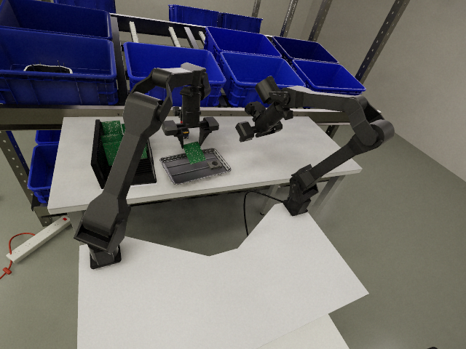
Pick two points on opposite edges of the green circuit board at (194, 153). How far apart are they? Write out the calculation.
Physical size ~ 7.7 cm
Opposite edges: (190, 143), (198, 162)
Size in pixels = sqrt((198 - 190)**2 + (162 - 143)**2) = 21 px
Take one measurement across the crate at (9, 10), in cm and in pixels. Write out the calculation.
Physical size ~ 14.0 cm
Opposite edges: (55, 33), (58, 3)
Size in pixels = sqrt((58 - 55)**2 + (33 - 3)**2) = 30 px
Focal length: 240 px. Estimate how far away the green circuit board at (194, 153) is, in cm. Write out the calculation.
Depth = focal length * physical size / size in pixels = 240 * 7.7 / 21 = 88.0 cm
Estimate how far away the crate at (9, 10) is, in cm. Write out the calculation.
Depth = focal length * physical size / size in pixels = 240 * 14.0 / 30 = 112.0 cm
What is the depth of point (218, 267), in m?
0.626
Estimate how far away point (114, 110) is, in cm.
102.4
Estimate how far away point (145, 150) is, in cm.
86.7
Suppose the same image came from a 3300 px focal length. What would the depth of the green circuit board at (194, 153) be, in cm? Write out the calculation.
Depth = focal length * physical size / size in pixels = 3300 * 7.7 / 21 = 1210.0 cm
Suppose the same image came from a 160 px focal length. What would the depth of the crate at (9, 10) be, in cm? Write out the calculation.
Depth = focal length * physical size / size in pixels = 160 * 14.0 / 30 = 74.7 cm
